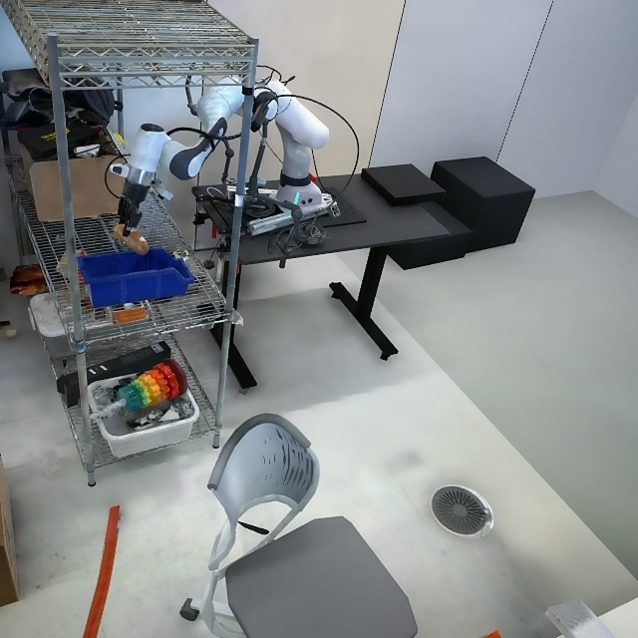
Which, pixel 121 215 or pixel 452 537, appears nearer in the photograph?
pixel 121 215

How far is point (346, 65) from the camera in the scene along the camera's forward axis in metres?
3.52

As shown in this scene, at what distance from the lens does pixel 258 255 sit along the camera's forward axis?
248.0 cm

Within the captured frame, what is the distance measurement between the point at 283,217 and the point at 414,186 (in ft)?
2.52

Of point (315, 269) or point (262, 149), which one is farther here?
point (315, 269)

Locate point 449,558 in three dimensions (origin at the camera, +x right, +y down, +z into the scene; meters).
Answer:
(0.491, 0.904, 2.432)

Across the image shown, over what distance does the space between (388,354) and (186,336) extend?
100.2cm

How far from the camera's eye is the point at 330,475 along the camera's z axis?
104.38 inches

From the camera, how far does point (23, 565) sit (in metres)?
2.15

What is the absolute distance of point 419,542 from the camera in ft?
8.09

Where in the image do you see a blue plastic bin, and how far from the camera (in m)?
[97,272], 2.171 m

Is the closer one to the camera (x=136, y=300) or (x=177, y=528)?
(x=136, y=300)

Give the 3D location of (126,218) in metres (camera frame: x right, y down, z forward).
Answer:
(-0.612, -0.318, 2.045)

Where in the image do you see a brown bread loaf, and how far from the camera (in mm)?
[136, 237], 2092 mm

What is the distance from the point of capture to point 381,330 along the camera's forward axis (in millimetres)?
3462

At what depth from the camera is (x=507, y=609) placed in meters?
2.31

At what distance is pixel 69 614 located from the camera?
6.736ft

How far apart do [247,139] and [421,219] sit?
1.28 m

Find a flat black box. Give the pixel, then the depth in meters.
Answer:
(395, 180), 3.086 meters

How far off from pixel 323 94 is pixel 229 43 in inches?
77.68
